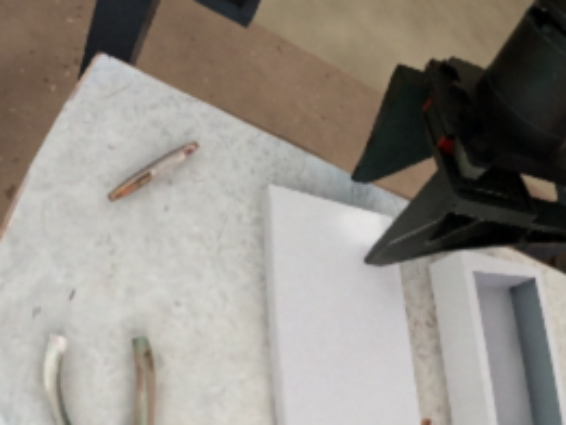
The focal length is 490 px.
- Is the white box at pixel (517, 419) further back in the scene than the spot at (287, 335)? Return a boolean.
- True
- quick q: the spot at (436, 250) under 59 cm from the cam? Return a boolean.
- True
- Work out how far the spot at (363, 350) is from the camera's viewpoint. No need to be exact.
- Approx. 29 cm.
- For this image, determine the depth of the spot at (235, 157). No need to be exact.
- Approx. 32 cm.
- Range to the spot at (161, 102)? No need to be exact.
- Approx. 31 cm.
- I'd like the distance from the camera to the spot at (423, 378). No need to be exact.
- Approx. 31 cm.
